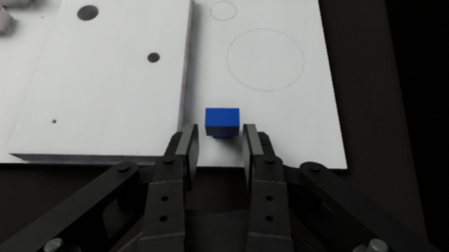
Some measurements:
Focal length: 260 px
1. Is the spot at pixel (21,116) on the left or right of the gripper as seen in the photo?
Options: right | left
left
2. Which gripper-frame move puts the fingers right at the blue block at (229,119) (cm)? A rough figure will do.
1 cm right, 1 cm up and 1 cm forward.
3. What would it take, sideways and vertically, for the arm to point at the spot at pixel (66,48)?
Options: 12 cm right and 4 cm down | 12 cm left and 4 cm up | 12 cm right and 4 cm up | 12 cm left and 4 cm down
12 cm left and 4 cm up
4. how far forward along the gripper's pointing direction is the spot at pixel (66,48) relative to the finger tips
Options: 7 cm | 28 cm | 14 cm | 3 cm
7 cm
5. How far forward until the jaws are level with the spot at pixel (21,116)?
Options: 2 cm | 1 cm
2 cm
